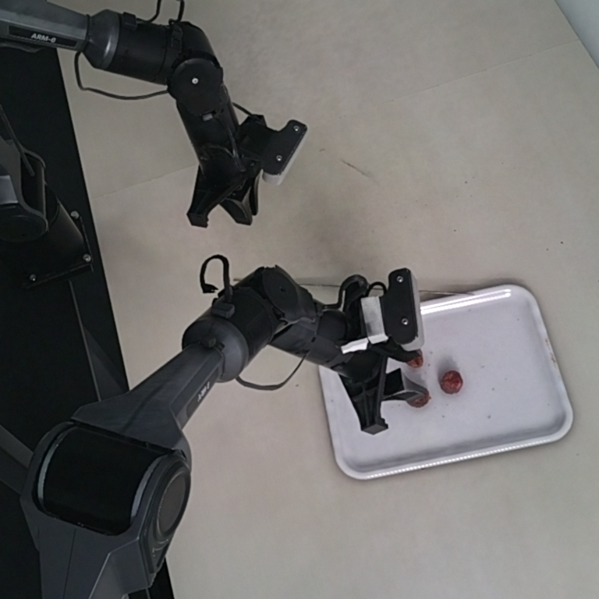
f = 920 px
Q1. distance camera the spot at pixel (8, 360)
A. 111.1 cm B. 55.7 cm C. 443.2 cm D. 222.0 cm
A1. A.

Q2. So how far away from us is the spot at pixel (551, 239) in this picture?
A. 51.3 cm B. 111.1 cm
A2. B.

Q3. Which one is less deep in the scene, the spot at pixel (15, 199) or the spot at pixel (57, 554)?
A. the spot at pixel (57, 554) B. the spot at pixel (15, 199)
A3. A.

